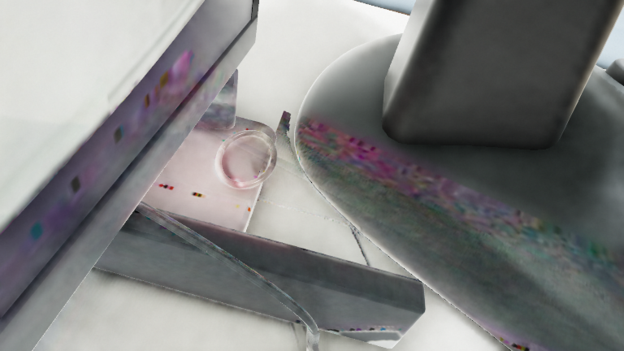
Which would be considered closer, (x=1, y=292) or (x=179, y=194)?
(x=1, y=292)

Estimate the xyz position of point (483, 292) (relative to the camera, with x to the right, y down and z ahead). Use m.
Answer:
(0.063, 0.043, 0.139)

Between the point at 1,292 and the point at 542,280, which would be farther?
the point at 542,280

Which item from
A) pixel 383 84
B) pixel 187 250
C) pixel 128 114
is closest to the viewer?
pixel 128 114

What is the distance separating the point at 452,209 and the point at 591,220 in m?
0.05

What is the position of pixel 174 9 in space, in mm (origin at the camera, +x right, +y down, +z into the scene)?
(-30, -37, 83)

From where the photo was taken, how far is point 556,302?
0.13 meters

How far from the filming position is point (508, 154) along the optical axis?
0.516 feet

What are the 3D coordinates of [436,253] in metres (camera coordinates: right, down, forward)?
(0.048, 0.030, 0.146)

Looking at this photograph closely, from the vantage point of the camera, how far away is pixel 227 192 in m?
0.15

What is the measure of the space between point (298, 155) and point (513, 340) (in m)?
0.11

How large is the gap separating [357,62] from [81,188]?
17.9cm

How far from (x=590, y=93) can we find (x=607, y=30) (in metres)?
0.07

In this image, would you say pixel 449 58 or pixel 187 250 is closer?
pixel 187 250

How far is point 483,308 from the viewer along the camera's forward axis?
0.452 feet

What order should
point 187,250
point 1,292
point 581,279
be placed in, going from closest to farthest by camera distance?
point 1,292
point 187,250
point 581,279

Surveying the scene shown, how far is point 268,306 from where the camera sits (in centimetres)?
12.3

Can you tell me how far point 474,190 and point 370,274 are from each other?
0.215 ft

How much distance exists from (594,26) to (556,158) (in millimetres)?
53

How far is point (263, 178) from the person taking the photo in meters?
0.16

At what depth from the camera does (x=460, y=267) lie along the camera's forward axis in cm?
14.3

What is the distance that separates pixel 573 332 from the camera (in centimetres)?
12.9

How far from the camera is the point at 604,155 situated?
0.16 metres
